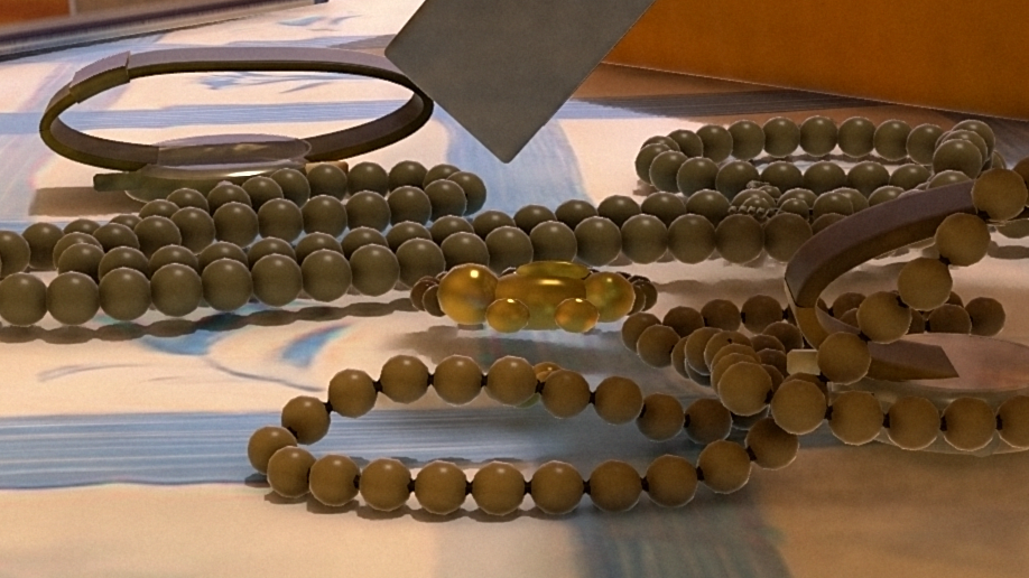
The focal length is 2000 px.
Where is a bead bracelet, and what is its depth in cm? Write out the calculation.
Location: (479, 288)
Opposite edges: (410, 297), (657, 297)
Size in pixels = 657 - 410 = 247 px
Physical size ≈ 3.8 cm
Distance = focal length × physical size / size in pixels = 2000 × 3.8 / 247 = 30.8 cm
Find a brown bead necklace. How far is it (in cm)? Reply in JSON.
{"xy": [932, 304], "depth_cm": 23.4}
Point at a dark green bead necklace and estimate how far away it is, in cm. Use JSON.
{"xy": [769, 218], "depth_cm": 35.4}
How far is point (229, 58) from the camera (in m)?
0.40
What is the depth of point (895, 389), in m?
0.25
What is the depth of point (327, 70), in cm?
39.6
